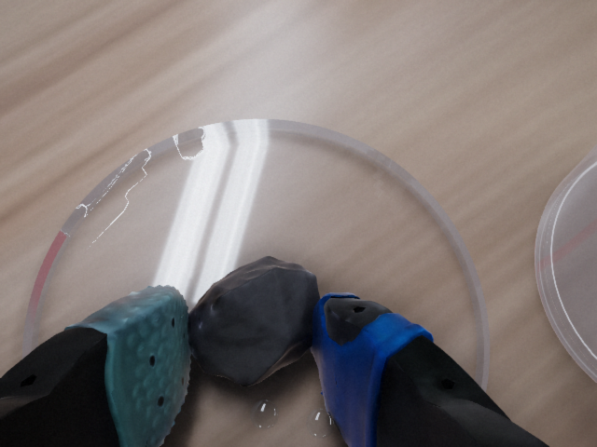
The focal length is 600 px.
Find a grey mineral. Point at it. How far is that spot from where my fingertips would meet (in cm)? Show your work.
Where the fingertips would meet: at (255, 310), depth ≈ 11.8 cm
Grey mineral: at (282, 298), depth ≈ 10.9 cm
Ahead = object depth − fingertip depth = 10.9 − 11.8 = -0.9 cm
Right of the fingertips ≈ 0.5 cm
Down from the fingertips ≈ -0.4 cm
Straight-line distance = √(ahead² + right² + down²) = √((-0.9)² + 0.5² + (-0.4)²) = 1.1 cm
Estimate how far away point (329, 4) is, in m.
0.151
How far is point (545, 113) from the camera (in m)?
0.141
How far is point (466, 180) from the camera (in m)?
0.135
